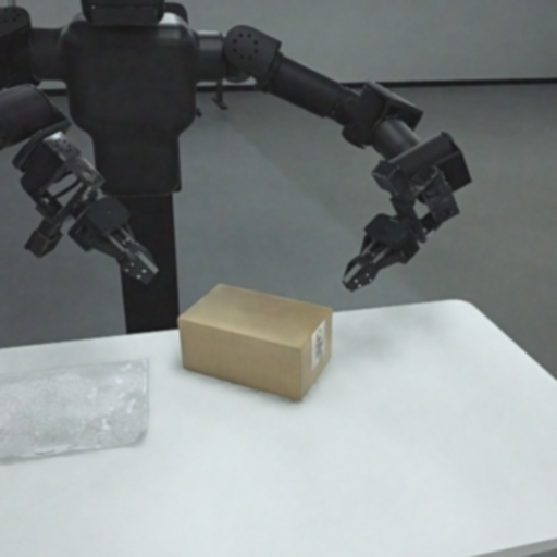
Work out how far the bubble wrap @ (100, 412) is from the camera's viewpoint. (Unit: centimetres) Round it. Digits only. 96
How far do you reckon the spot at (93, 343) is from the bubble wrap @ (100, 412) (centimetres)? Round it. Digits only. 22
Say which is nearer to the lens: the brown cardboard carton @ (259, 336) or the spot at (144, 307). brown cardboard carton @ (259, 336)
Camera distance of the spot at (93, 343) (centimetres)? Round it. Digits only. 114
